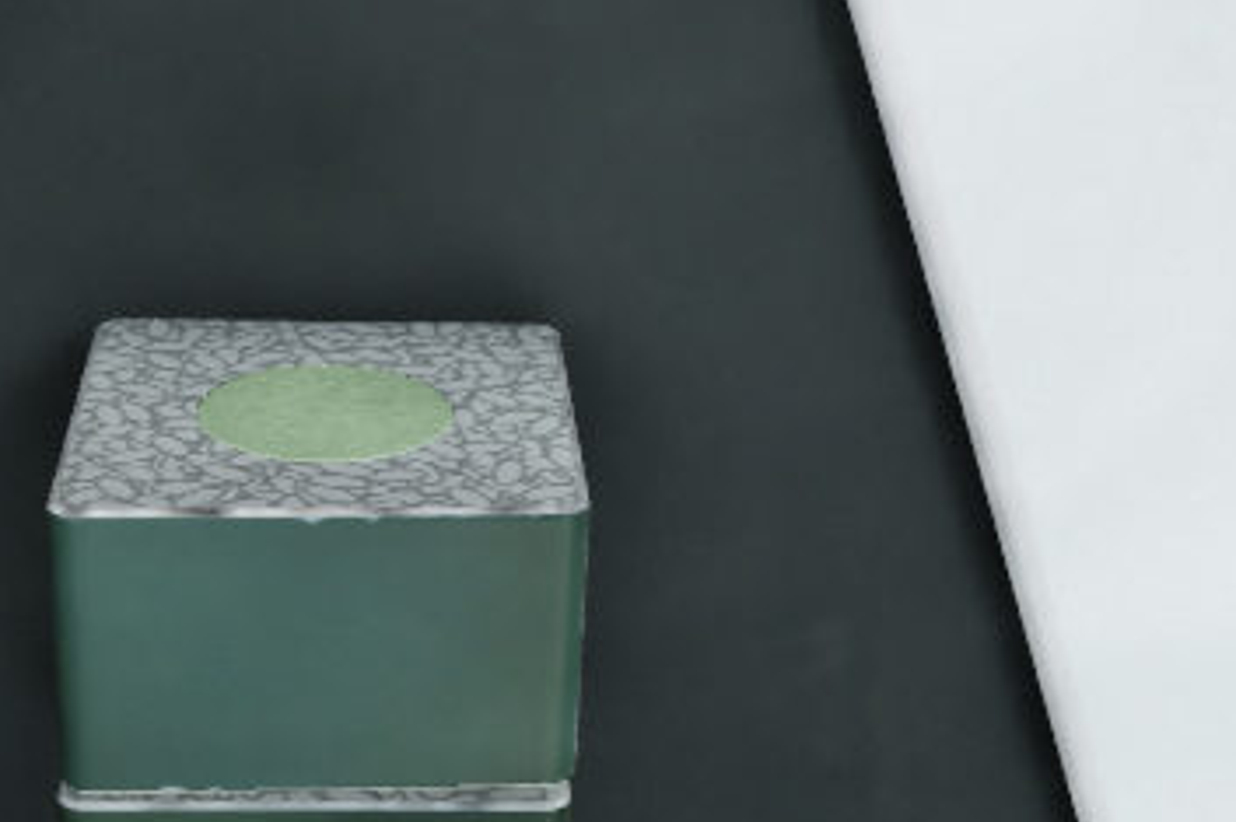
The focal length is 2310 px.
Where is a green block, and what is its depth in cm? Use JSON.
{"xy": [390, 568], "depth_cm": 15.6}
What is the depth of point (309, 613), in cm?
15.8
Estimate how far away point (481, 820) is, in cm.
16.6
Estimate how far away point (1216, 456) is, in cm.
18.8
